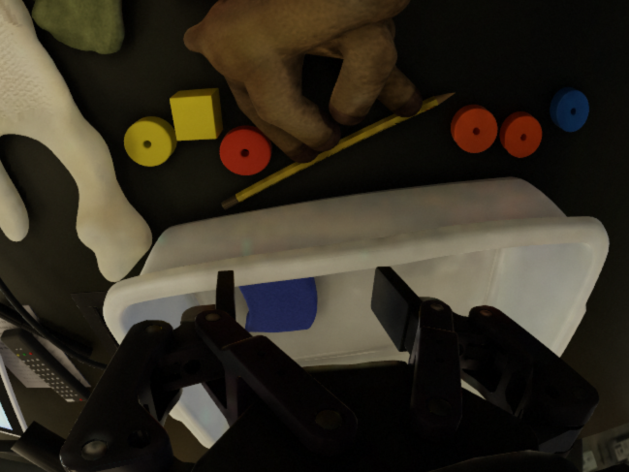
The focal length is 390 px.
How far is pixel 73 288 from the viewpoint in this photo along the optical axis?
1.128 feet

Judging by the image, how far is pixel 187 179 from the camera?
28.7cm

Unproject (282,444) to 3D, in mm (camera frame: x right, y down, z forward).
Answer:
(-6, 43, 72)

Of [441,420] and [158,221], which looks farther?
[158,221]

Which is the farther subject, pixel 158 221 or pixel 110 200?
pixel 158 221

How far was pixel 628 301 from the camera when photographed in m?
0.45

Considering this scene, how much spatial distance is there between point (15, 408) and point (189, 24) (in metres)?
0.55

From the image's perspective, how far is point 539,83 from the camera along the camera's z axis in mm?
257

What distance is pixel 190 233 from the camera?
281 mm

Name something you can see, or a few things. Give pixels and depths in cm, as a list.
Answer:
- radish toy (89,14): 18.0 cm

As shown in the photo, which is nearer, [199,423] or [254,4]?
[254,4]

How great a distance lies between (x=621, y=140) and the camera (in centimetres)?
28.7

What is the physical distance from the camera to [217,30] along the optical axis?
17.6 centimetres

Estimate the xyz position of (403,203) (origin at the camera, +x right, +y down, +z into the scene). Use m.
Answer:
(0.064, -0.024, 0.275)

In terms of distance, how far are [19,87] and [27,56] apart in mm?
23

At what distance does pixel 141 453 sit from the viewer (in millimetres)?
63

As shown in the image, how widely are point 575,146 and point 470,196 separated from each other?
0.432ft

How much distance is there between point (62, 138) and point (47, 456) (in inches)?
8.44
